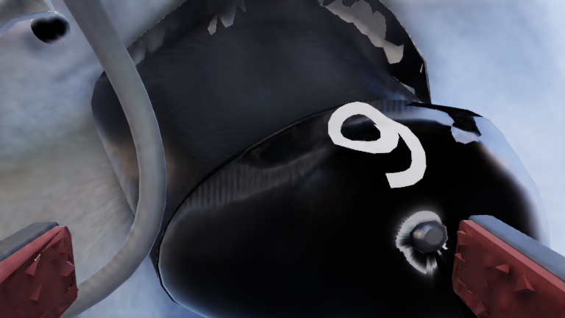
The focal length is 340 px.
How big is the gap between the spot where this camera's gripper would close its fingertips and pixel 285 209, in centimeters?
5.6

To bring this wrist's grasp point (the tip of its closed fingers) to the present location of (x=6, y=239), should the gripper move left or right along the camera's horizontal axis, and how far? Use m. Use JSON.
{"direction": "left", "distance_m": 0.047}

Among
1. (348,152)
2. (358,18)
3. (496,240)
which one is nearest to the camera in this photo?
(496,240)

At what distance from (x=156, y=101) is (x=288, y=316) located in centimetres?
15.9

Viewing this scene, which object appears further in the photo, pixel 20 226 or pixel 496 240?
pixel 20 226

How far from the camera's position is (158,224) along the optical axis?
0.16 metres

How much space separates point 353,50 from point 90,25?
0.16 m

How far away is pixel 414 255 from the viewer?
4.44 inches

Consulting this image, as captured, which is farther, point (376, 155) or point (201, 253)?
point (201, 253)

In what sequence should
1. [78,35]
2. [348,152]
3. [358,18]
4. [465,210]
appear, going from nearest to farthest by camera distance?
1. [465,210]
2. [348,152]
3. [78,35]
4. [358,18]

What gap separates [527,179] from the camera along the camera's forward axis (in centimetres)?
13.5

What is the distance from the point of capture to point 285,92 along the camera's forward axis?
0.22 m

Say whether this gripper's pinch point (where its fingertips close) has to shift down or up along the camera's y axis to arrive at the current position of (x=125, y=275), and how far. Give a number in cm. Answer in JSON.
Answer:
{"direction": "down", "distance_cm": 3.2}

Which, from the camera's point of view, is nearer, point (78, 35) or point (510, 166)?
point (510, 166)

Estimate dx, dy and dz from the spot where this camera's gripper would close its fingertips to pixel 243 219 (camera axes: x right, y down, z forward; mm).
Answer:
(-13, 4, 67)

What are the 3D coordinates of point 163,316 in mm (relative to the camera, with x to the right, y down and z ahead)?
(-82, 109, 234)

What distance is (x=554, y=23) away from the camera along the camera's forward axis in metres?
0.17

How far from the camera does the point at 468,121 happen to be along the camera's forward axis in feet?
0.49

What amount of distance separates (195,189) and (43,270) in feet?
0.45

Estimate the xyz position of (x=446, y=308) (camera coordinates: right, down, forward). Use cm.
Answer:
(5.2, 4.8, 10.8)

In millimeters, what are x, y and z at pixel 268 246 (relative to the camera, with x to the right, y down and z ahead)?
(-5, 33, 127)

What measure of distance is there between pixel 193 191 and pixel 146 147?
0.05m

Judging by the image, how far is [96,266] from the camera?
0.24 m

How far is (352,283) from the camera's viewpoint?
11.3 centimetres

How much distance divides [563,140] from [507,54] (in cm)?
5.5

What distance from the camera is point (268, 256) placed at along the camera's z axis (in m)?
0.12

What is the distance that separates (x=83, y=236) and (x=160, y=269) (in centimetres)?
10.9
